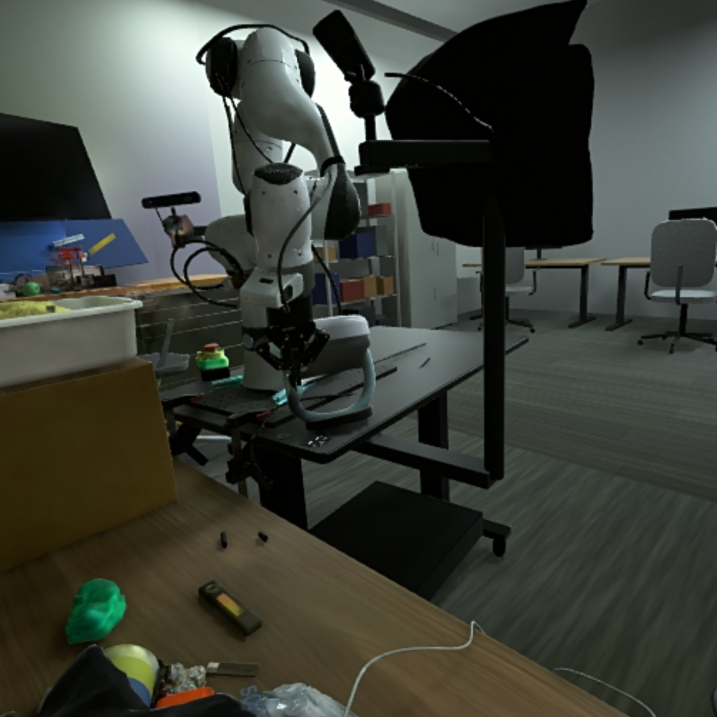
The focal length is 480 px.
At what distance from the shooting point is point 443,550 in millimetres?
1471

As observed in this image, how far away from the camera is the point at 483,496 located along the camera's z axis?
2.133 meters

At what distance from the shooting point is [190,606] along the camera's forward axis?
23.93 inches

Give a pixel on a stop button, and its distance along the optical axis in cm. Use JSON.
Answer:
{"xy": [206, 364], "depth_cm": 130.8}

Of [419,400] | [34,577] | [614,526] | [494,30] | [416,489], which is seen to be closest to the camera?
[494,30]

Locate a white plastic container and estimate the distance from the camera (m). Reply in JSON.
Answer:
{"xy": [52, 349], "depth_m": 0.702}

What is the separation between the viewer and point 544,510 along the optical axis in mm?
1995

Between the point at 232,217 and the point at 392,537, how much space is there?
1.081 meters

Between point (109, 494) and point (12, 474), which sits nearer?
point (12, 474)

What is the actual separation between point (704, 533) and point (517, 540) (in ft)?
2.227

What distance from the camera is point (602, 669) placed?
127.1 cm

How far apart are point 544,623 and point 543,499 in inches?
28.23

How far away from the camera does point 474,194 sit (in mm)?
688

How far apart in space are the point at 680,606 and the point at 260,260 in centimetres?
160.9

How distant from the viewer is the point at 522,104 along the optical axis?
2.013 ft

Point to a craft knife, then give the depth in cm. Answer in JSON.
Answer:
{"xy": [249, 623], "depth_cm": 55.7}

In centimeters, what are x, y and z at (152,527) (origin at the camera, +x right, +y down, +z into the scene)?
(-33.7, 27.7, 78.8)

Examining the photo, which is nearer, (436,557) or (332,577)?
(332,577)

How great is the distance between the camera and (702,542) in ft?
5.708

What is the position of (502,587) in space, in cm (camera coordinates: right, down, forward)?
(46.8, 74.9, 158.2)

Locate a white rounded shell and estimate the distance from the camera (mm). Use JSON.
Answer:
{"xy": [344, 329], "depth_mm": 884}
